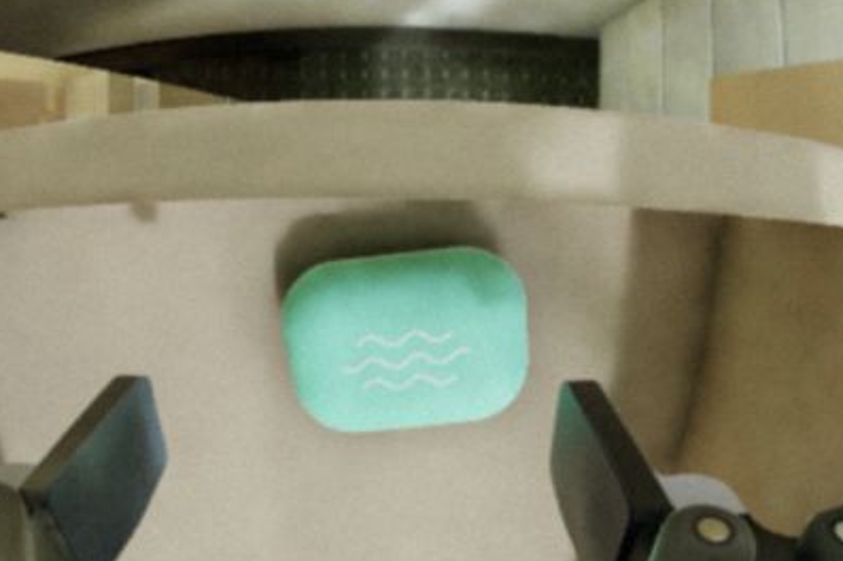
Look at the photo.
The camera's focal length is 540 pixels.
Operator: How wide does the hand have to open to take the mint earbud case?
Robot: roughly 5.8 cm
Operator: Tell me how far into the scene the mint earbud case sits, measured from the camera.
Robot: roughly 12.4 cm
